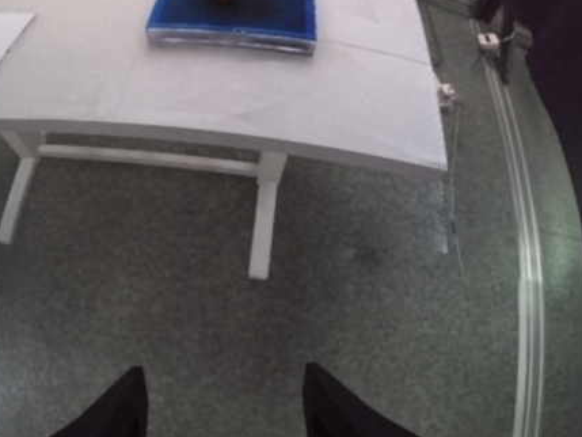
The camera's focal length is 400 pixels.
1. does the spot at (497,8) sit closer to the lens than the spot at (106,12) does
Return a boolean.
false
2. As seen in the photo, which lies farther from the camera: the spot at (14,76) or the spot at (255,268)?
the spot at (255,268)
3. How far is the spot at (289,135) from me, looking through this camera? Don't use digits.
two hundred seventy-four millimetres
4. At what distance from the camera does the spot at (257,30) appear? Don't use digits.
two hundred eighty-five millimetres
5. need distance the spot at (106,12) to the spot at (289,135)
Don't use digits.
two hundred seven millimetres
